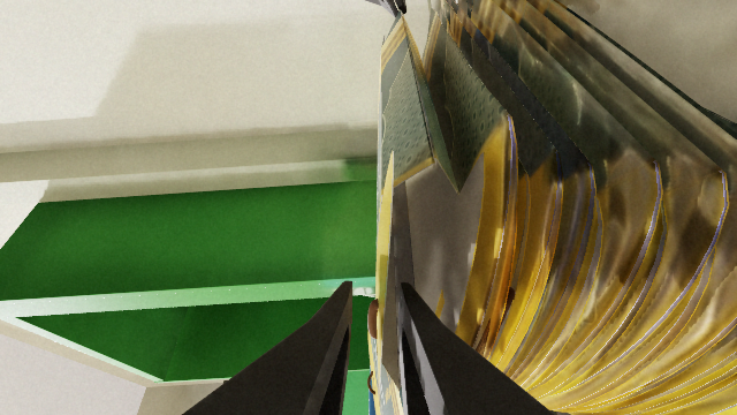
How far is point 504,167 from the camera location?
2.80 inches

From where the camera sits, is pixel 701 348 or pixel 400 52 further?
pixel 400 52

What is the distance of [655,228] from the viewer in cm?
7.7

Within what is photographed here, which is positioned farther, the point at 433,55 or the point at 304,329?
the point at 433,55

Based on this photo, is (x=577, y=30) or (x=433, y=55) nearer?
(x=577, y=30)

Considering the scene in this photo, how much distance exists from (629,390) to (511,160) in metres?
0.095

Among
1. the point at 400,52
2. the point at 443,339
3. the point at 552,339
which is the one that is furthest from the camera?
the point at 400,52

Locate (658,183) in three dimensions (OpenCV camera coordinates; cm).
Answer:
(6.5, -0.5, 7.2)

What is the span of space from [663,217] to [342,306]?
8.1 centimetres

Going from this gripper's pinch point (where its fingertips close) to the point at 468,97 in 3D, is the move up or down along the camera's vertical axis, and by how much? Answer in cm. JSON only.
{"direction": "up", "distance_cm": 6.5}

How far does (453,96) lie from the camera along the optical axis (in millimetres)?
120

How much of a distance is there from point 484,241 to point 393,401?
10.33 inches

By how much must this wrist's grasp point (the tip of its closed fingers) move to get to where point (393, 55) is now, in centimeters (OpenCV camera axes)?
(1.0, -11.1, 5.5)

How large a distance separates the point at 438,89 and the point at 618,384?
13.2cm

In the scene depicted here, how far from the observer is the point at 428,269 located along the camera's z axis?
0.480 feet

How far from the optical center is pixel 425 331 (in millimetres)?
74

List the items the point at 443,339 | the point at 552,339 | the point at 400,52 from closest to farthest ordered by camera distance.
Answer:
1. the point at 443,339
2. the point at 552,339
3. the point at 400,52

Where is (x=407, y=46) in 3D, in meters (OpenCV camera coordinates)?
(0.018, -0.076, 0.152)

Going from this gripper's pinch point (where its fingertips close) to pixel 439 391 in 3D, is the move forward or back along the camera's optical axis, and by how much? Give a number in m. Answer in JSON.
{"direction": "back", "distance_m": 0.061}

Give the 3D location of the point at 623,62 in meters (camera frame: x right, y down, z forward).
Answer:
(0.080, -0.046, 0.101)

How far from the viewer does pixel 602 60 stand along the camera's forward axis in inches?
4.34

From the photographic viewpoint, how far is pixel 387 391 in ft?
1.025

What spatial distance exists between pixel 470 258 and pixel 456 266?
0.57 inches

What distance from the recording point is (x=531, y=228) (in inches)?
3.72

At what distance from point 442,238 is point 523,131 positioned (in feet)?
0.144

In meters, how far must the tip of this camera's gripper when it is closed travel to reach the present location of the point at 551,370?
0.070

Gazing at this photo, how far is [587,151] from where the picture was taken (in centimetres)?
9.5
